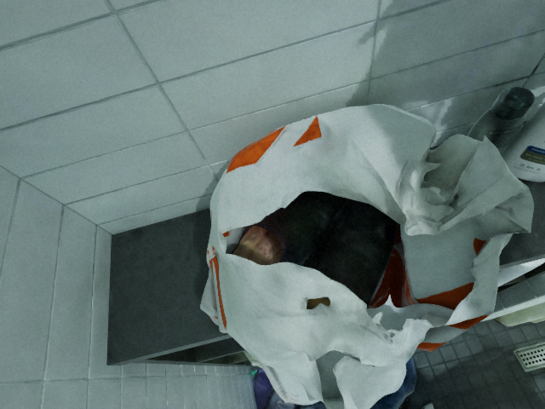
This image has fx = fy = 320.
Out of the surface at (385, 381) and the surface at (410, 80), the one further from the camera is the surface at (410, 80).
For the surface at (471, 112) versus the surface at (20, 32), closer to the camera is the surface at (20, 32).
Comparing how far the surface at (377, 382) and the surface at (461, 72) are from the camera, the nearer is the surface at (377, 382).
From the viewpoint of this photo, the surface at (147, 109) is 35 centimetres away.
